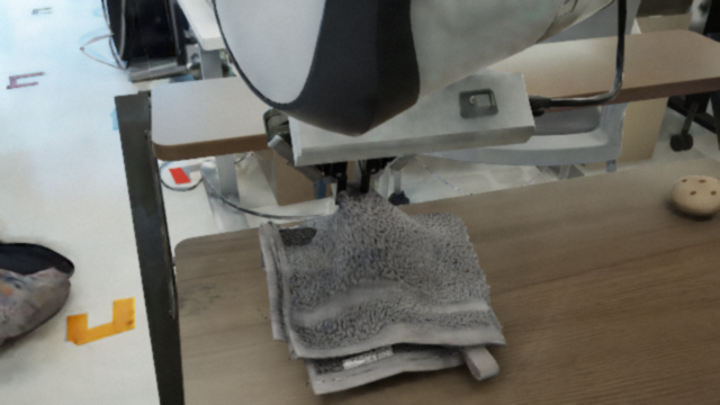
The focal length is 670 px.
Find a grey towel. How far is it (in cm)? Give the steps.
Position in the image: (415, 285)
Edges: (269, 293), (484, 275)
Apparent size = √((484 − 269)² + (293 − 275)²) = 216 px
Physical size ≈ 17.6 cm
Distance from the camera = focal length × physical size / apparent size = 670 × 17.6 / 216 = 54.6 cm
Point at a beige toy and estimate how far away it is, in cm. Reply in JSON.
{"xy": [690, 198], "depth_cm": 67.8}
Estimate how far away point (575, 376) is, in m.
0.51
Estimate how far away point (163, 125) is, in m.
0.59
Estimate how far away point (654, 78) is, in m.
0.67
